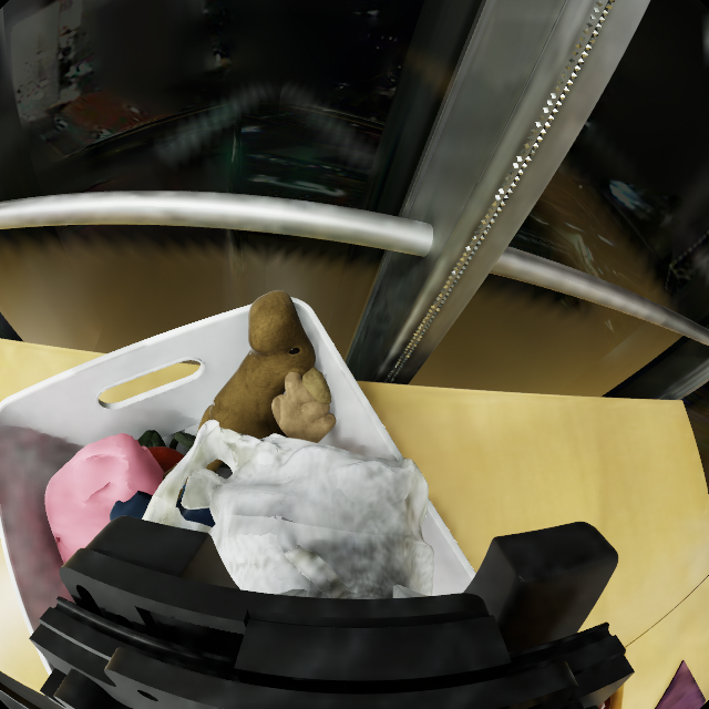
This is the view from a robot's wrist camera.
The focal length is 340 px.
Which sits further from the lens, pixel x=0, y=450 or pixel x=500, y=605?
pixel x=0, y=450
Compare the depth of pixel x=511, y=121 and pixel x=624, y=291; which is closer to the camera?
pixel x=511, y=121
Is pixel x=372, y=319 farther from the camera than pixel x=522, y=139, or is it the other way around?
pixel x=372, y=319
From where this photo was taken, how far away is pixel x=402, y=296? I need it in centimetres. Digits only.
41.1
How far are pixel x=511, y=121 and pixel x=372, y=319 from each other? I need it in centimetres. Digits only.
38.8
